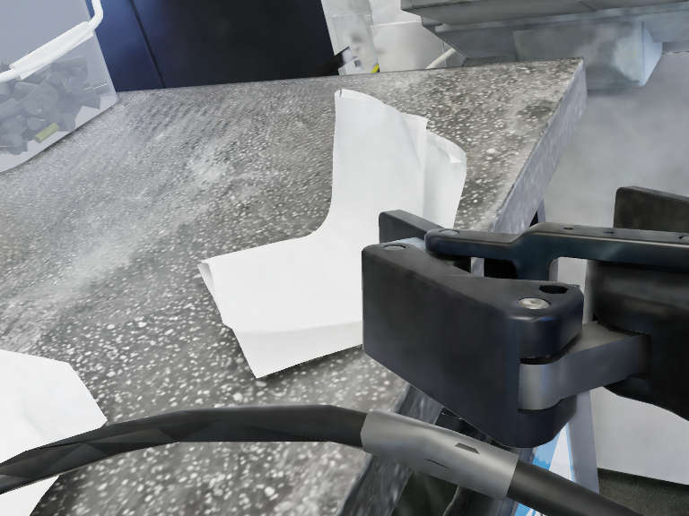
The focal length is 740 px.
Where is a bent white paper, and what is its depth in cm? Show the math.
Position in the image: (262, 298)
Edges: (242, 350), (428, 118)
Span in the image = sqrt((428 - 242)^2 + (350 - 118)^2) = 297 px
True span ≈ 11.8 cm
Depth = focal length * true span / span in the image = 740 * 11.8 / 297 = 29.4 cm
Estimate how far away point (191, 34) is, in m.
1.071
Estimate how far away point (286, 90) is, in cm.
58.5
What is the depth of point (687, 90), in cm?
79.4
